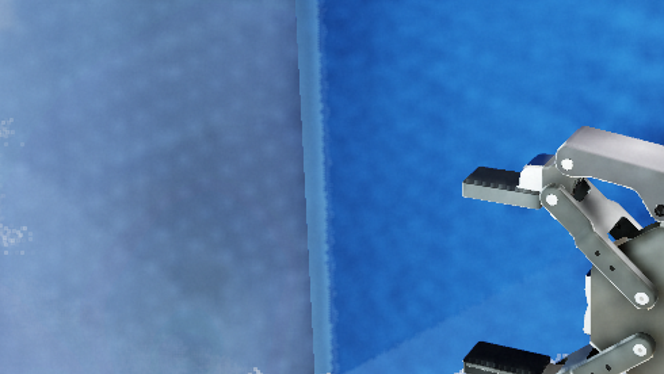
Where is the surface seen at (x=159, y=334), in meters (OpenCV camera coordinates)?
(-0.120, 0.102, 0.974)

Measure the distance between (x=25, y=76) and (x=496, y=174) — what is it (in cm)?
34.3

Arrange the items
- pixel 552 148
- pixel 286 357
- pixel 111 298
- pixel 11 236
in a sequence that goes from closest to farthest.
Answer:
pixel 552 148
pixel 11 236
pixel 111 298
pixel 286 357

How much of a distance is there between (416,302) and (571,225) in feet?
1.037

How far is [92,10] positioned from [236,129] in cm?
14.5

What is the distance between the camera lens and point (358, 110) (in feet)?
3.081

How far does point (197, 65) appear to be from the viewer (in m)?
0.932

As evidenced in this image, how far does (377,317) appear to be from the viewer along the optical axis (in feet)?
3.212

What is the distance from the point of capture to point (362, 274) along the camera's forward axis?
987 millimetres

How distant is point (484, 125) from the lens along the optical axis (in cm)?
79.4

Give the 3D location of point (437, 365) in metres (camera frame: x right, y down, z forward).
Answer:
(0.068, 0.115, 0.910)

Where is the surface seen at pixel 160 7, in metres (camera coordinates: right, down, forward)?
(-0.110, -0.115, 0.902)

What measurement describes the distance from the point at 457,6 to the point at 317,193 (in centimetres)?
27.1

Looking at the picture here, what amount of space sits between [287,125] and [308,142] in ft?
0.119

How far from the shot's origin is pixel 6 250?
0.879m

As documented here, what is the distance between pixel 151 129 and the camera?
923 mm

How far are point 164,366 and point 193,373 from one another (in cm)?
2.7

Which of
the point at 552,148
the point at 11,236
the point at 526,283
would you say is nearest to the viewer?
the point at 552,148

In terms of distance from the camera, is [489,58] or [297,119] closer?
[489,58]

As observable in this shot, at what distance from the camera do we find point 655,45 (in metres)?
0.642

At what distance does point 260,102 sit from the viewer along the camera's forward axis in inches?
38.36

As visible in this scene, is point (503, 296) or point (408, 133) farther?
point (408, 133)

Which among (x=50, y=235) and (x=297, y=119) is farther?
(x=297, y=119)
